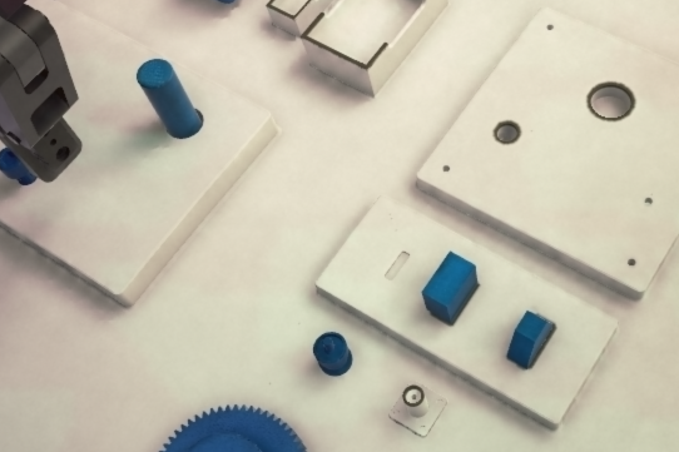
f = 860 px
(1) What does the blue cylinder at (160, 88) measure across, in cm?
Solution: 1.5
(2) Along the viewing direction, how far away is the blue cylinder at (160, 88), in cm?
Solution: 35.8
(3) Can u tell how long the blue cylinder at (160, 88) is
Report lengths in cm.
Solution: 4.0
(4) How far does the camera sit from the blue small block at (464, 279), in cm?
Solution: 33.5
(5) Depth of the small blue stepped cylinder at (336, 347) from the viewer, in cm?
Solution: 34.0
